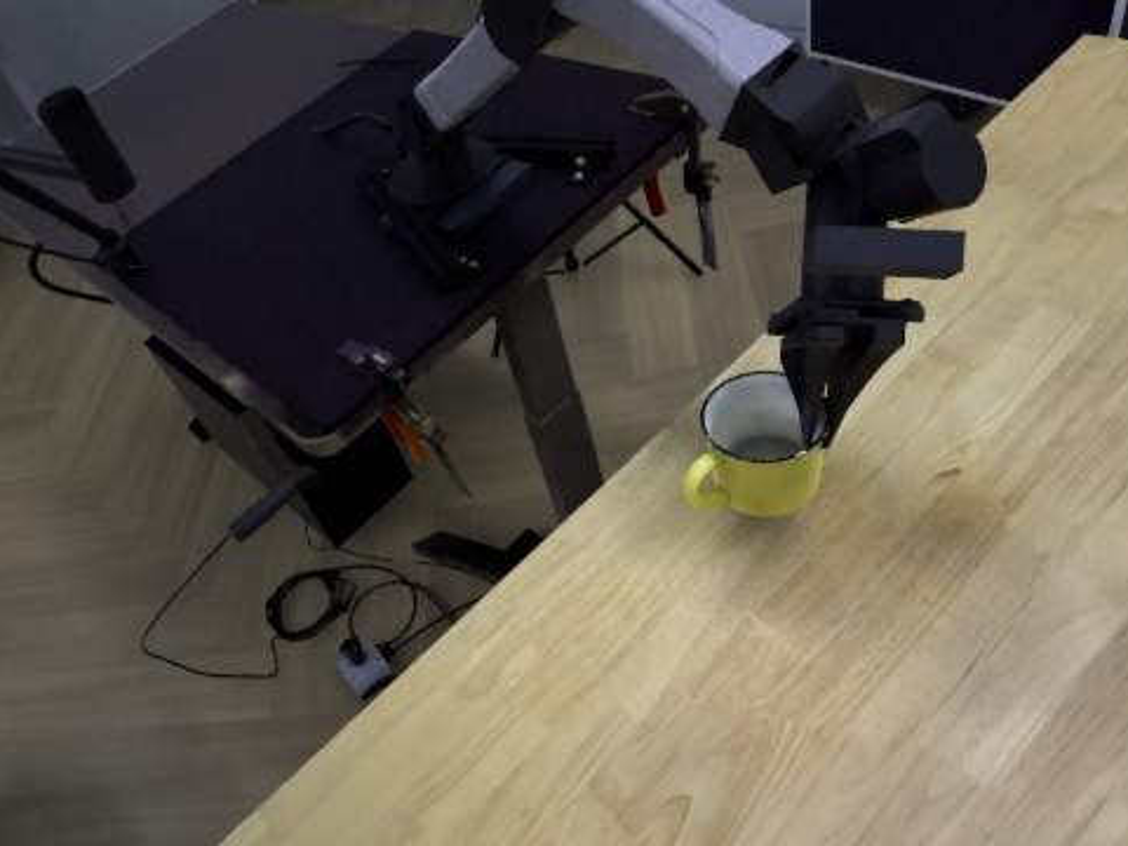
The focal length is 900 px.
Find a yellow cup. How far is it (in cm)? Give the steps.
Position in the image: (755, 410)
Edges: (745, 512), (771, 371)
Size in the image = √((771 - 745)² + (512 - 371)²) = 143 px
Physical size ≈ 11.7 cm
Depth = focal length × physical size / size in the image = 900 × 11.7 / 143 = 73.6 cm
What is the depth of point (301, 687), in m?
1.65
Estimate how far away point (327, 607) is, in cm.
174.2
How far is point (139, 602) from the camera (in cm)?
190.4
